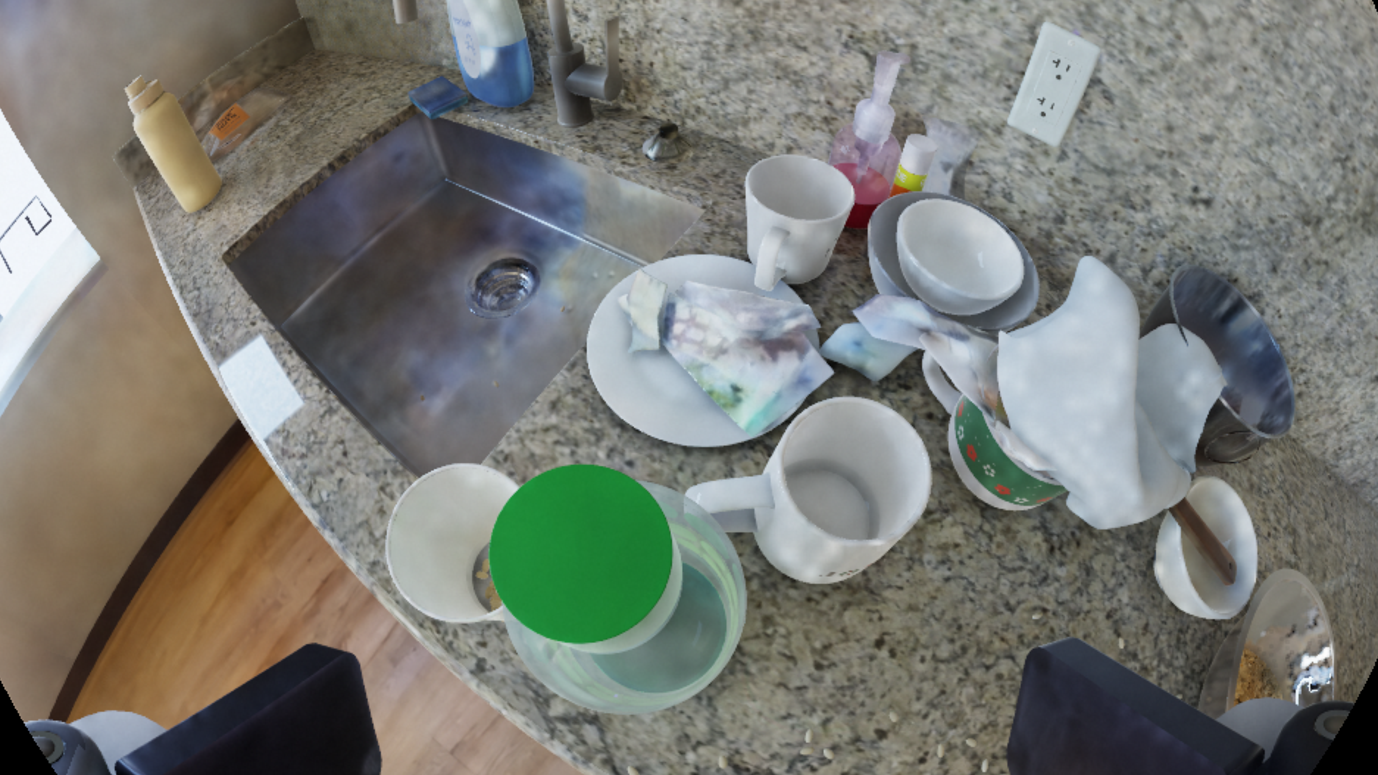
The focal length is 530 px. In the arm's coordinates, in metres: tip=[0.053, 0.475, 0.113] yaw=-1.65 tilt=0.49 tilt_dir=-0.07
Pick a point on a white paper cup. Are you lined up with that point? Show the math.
White paper cup: pixel (441, 530)
Going straight down, the gripper lands at: (691, 685)
Gap right in the picture ≈ -0.153 m
Gap up in the picture ≈ 0.077 m
Picture right, in the arm's axes = (cos(yaw), sin(yaw)) = (cos(-1.65), sin(-1.65)) = (-0.079, -0.997)
Picture up, in the arm's axes = (-sin(yaw), cos(yaw)) = (0.997, -0.079)
Move = gap right · picture right + gap up · picture up = -0.153 · (-0.079, -0.997) + 0.077 · (0.997, -0.079) = (0.089, 0.146) m
Goal = tip + move = (0.053, 0.475) + (0.089, 0.146) = (0.142, 0.621) m
Distance to move = √(0.089² + 0.146²) = 0.171 m
Lined up (within 0.02 m)? 0.171 ≥ 0.02, so no
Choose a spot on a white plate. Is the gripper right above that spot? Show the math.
White plate: pixel (694, 416)
Going straight down, the gripper lands at: (691, 685)
Gap right in the picture ≈ 0.005 m
Gap up in the picture ≈ 0.188 m
Picture right, in the arm's axes = (cos(yaw), sin(yaw)) = (cos(-1.65), sin(-1.65)) = (-0.079, -0.997)
Picture up, in the arm's axes = (-sin(yaw), cos(yaw)) = (0.997, -0.079)
Move = gap right · picture right + gap up · picture up = 0.005 · (-0.079, -0.997) + 0.188 · (0.997, -0.079) = (0.187, -0.020) m
Goal = tip + move = (0.053, 0.475) + (0.187, -0.020) = (0.240, 0.455) m
Distance to move = √(0.187² + (-0.020)²) = 0.188 m
Lined up (within 0.02 m)? 0.188 ≥ 0.02, so no
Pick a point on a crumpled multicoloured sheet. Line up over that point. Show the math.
Crumpled multicoloured sheet: pixel (722, 356)
Going straight down, the gripper lands at: (691, 685)
Gap right in the picture ≈ 0.028 m
Gap up in the picture ≈ 0.233 m
Picture right, in the arm's axes = (cos(yaw), sin(yaw)) = (cos(-1.65), sin(-1.65)) = (-0.079, -0.997)
Picture up, in the arm's axes = (-sin(yaw), cos(yaw)) = (0.997, -0.079)
Move = gap right · picture right + gap up · picture up = 0.028 · (-0.079, -0.997) + 0.233 · (0.997, -0.079) = (0.230, -0.046) m
Goal = tip + move = (0.053, 0.475) + (0.230, -0.046) = (0.283, 0.429) m
Distance to move = √(0.230² + (-0.046)²) = 0.235 m
Lined up to begin with (within 0.02 m)? 0.235 ≥ 0.02, so no
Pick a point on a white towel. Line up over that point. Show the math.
White towel: pixel (1065, 396)
Going straight down, the gripper lands at: (691, 685)
Gap right in the picture ≈ 0.222 m
Gap up in the picture ≈ 0.125 m
Picture right, in the arm's axes = (cos(yaw), sin(yaw)) = (cos(-1.65), sin(-1.65)) = (-0.079, -0.997)
Picture up, in the arm's axes = (-sin(yaw), cos(yaw)) = (0.997, -0.079)
Move = gap right · picture right + gap up · picture up = 0.222 · (-0.079, -0.997) + 0.125 · (0.997, -0.079) = (0.107, -0.231) m
Goal = tip + move = (0.053, 0.475) + (0.107, -0.231) = (0.160, 0.244) m
Distance to move = √(0.107² + (-0.231)²) = 0.255 m
Lined up to begin with (within 0.02 m)? 0.255 ≥ 0.02, so no
